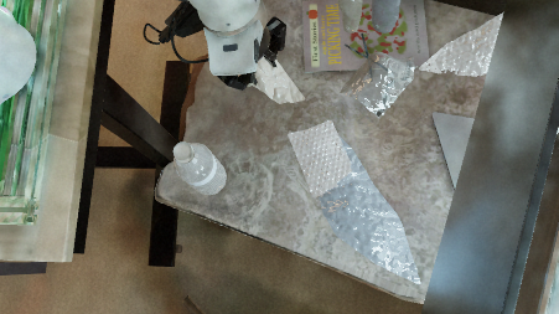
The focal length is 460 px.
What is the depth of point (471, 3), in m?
1.15
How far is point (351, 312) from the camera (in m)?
1.30
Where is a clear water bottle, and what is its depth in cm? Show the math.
Pixel: (211, 175)
Edges: (187, 183), (214, 156)
Apparent size = √((214 − 187)² + (183 − 156)²) = 38 px
Actual size ≈ 6.0 cm
Distance = focal length × actual size / apparent size = 460 × 6.0 / 38 = 72.6 cm
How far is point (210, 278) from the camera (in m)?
1.38
